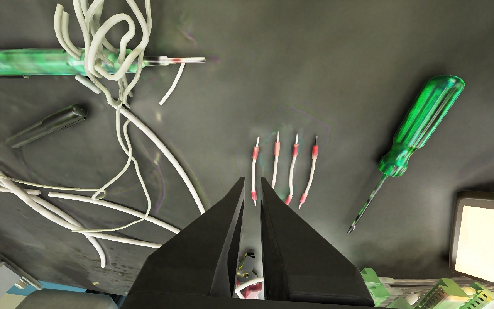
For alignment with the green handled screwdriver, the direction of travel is right.
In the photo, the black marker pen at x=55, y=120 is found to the left of the gripper.
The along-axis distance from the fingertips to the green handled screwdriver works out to 1.2 cm.
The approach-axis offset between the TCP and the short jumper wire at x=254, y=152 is 2.1 cm.
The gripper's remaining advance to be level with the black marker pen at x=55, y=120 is 1.3 cm.
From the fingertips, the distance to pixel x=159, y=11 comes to 11.3 cm.
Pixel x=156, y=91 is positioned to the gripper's left.
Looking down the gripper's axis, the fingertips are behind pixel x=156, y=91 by 2.4 cm.
